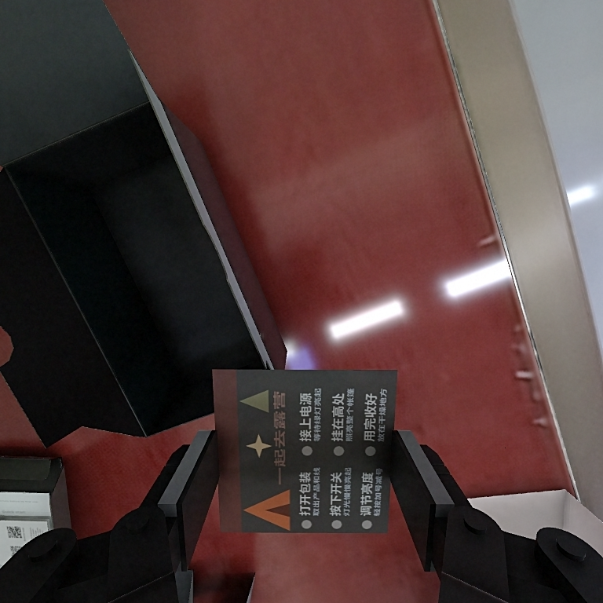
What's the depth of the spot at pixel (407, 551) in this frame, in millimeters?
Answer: 301
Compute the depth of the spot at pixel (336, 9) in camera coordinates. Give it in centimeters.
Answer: 21.7
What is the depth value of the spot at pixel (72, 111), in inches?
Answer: 6.3
